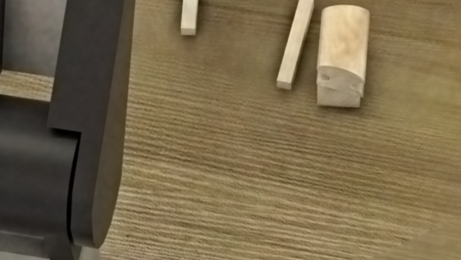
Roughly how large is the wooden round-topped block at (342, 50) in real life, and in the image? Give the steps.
True span ≈ 5.7 cm
Edge pixels: (339, 90), (346, 5)
Span in pixels = √((346 - 339)² + (90 - 5)²) = 85 px
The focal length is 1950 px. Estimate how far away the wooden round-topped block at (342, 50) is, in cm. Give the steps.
Distance = focal length · true span / span in pixels = 1950 · 5.7 / 85 = 130.8 cm
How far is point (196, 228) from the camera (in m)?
1.297
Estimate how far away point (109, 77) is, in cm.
85.7
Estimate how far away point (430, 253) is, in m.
1.286
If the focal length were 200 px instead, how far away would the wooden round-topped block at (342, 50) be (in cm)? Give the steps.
Distance = focal length · true span / span in pixels = 200 · 5.7 / 85 = 13.4 cm
